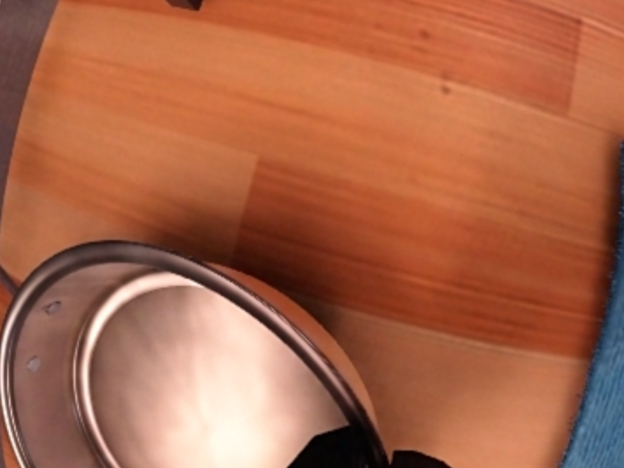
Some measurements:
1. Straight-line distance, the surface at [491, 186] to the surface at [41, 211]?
~133 millimeters.
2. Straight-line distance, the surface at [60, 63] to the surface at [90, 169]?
~38 millimeters.
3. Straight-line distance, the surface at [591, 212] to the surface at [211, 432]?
~114 millimeters.
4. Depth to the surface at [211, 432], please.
~105 millimeters.
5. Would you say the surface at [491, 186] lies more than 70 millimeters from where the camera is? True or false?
True.
